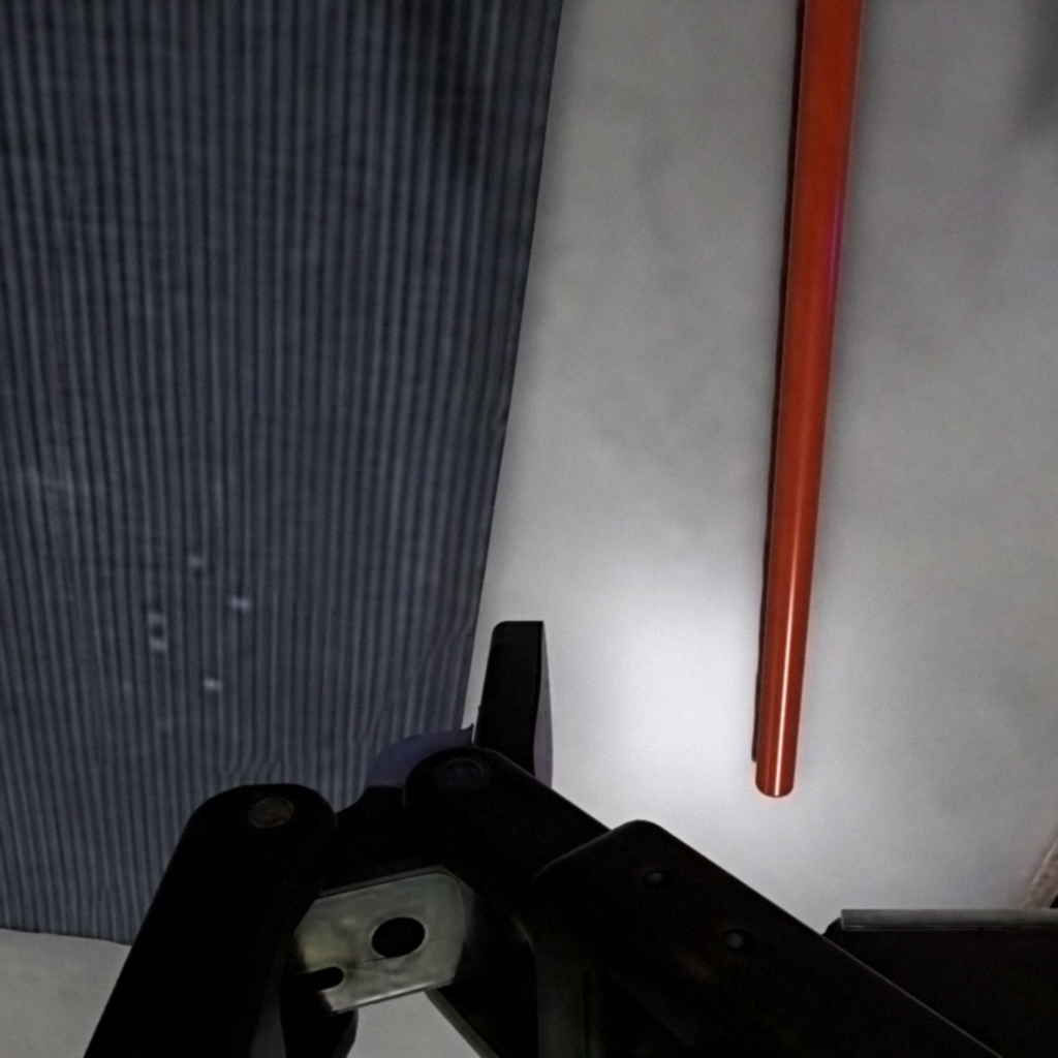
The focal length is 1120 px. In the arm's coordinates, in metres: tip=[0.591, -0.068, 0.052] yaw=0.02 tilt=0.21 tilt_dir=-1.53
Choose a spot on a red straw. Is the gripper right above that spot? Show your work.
Red straw: pixel (810, 211)
Spot straight below the gripper: (779, 477)
Error right in the picture ≈ 0.001 m
Error up in the picture ≈ 0.051 m
Picture right, in the arm's axes = (cos(yaw), sin(yaw)) = (cos(0.02), sin(0.02)) = (1.000, 0.020)
Picture up, in the arm's axes = (-sin(yaw), cos(yaw)) = (-0.020, 1.000)
Move = error right · picture right + error up · picture up = 0.001 · (1.000, 0.020) + 0.051 · (-0.020, 1.000) = (0.000, 0.051) m
Target = tip + move = (0.591, -0.068) + (0.000, 0.051) = (0.591, -0.017) m
Length of the move = √(0.000² + 0.051²) = 0.051 m
Lined up (within 0.02 m)? 0.051 ≥ 0.02, so no
